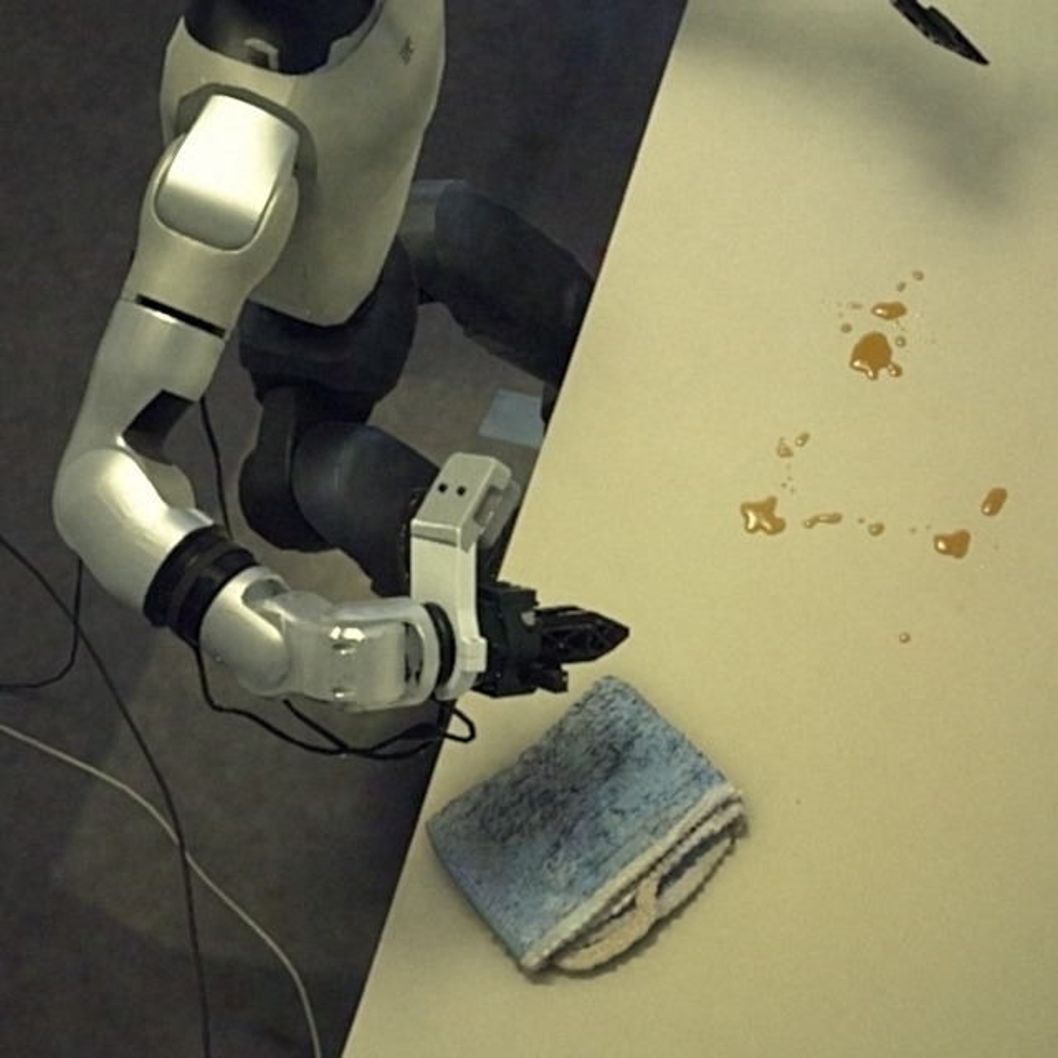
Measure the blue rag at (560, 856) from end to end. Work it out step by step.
Physical size ≈ 17.1 cm
Opposite edges: (483, 920), (695, 745)
Apparent size = √((695 − 483)² + (920 − 745)²) = 275 px
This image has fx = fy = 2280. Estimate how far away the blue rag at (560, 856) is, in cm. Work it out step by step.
Distance from the camera = focal length × physical size / apparent size = 2280 × 17.1 / 275 = 141.8 cm
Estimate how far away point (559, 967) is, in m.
1.396
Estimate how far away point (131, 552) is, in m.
1.287
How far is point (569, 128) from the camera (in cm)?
262.6
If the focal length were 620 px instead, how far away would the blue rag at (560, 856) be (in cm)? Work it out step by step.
Distance from the camera = focal length × physical size / apparent size = 620 × 17.1 / 275 = 38.6 cm
